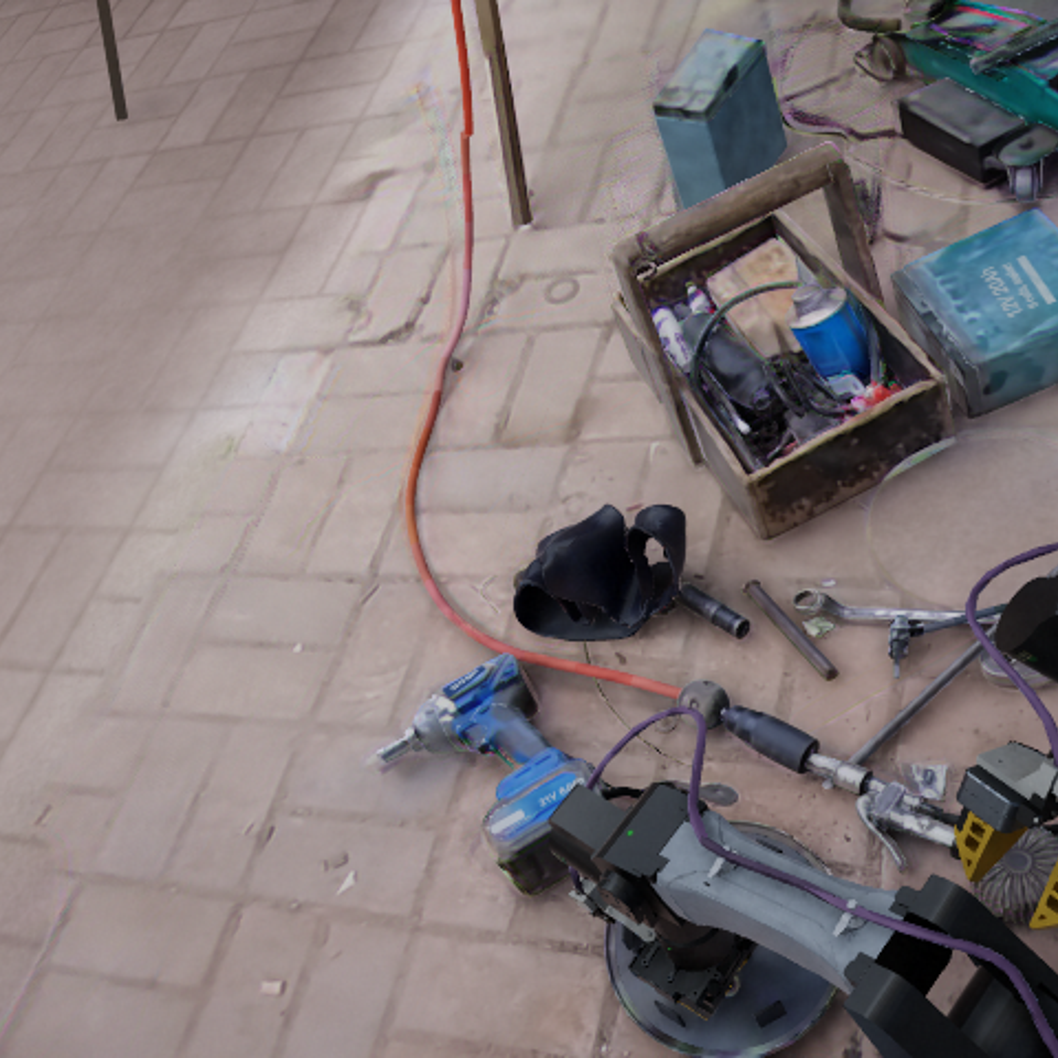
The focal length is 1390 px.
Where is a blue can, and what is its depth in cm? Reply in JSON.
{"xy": [838, 333], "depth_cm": 141.1}
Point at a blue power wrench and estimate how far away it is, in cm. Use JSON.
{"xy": [488, 697], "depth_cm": 134.4}
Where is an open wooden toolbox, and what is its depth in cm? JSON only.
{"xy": [794, 499], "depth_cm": 138.6}
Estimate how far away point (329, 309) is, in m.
1.99
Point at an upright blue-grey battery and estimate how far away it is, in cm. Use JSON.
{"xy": [702, 142], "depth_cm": 169.7}
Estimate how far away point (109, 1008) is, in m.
1.35
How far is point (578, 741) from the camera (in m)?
1.35
